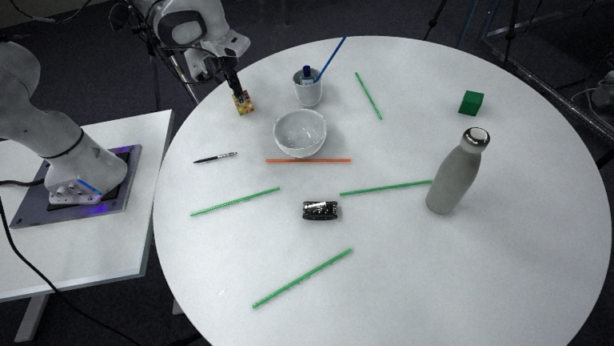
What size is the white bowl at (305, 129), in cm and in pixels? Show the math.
Real span ≈ 14.9 cm
Edge pixels: (273, 133), (325, 133)
Span in the image = 325 - 273 = 52 px
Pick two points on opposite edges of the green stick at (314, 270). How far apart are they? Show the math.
Real span ≈ 24.9 cm
Edge pixels: (252, 307), (351, 249)
Span in the image = √((351 - 252)² + (307 - 249)²) = 115 px
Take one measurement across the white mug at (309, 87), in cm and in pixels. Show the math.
Real span ≈ 8.9 cm
Edge pixels: (294, 87), (322, 87)
Span in the image = 322 - 294 = 28 px
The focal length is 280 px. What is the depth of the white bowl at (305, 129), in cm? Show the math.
Depth = focal length × real span / span in the image = 280 × 14.9 / 52 = 80.2 cm
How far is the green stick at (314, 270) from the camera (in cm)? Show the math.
Depth = focal length × real span / span in the image = 280 × 24.9 / 115 = 60.6 cm
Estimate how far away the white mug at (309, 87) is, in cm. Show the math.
Depth = focal length × real span / span in the image = 280 × 8.9 / 28 = 89.0 cm
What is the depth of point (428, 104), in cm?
89.3
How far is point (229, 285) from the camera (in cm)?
64.0
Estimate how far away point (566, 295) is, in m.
0.553
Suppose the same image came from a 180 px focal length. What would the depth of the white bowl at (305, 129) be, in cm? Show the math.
Depth = focal length × real span / span in the image = 180 × 14.9 / 52 = 51.6 cm
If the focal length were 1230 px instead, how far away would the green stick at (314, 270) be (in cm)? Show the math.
Depth = focal length × real span / span in the image = 1230 × 24.9 / 115 = 266.3 cm
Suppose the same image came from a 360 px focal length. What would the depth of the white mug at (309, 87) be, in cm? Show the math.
Depth = focal length × real span / span in the image = 360 × 8.9 / 28 = 114.4 cm
